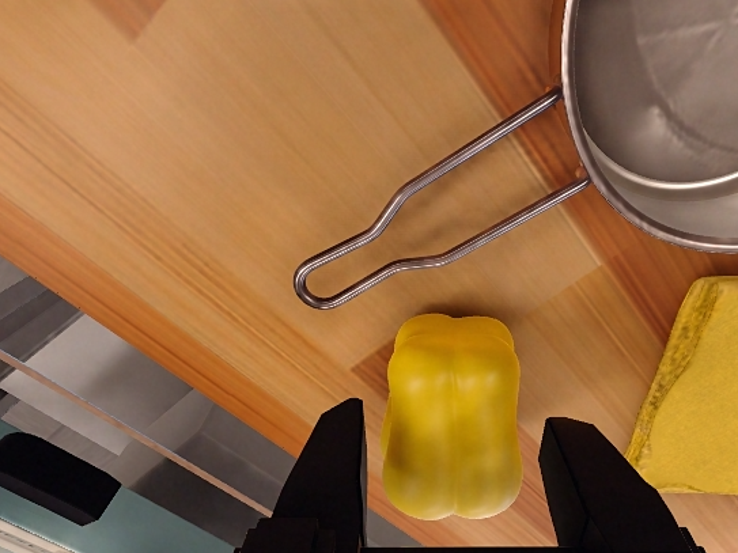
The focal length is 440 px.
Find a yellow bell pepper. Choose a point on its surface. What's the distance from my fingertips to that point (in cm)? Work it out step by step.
Where the fingertips would meet: at (454, 432), depth ≈ 13.0 cm
Yellow bell pepper: at (473, 411), depth ≈ 11.8 cm
Forward = object depth - fingertip depth = 11.8 - 13.0 = -1.2 cm
Right of the fingertips ≈ 0.4 cm
Down from the fingertips ≈ -0.9 cm
Distance = √(forward² + right² + down²) = √((-1.2)² + 0.4² + (-0.9)²) = 1.6 cm
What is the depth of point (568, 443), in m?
0.112
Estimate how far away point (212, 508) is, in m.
0.470
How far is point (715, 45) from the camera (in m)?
0.110
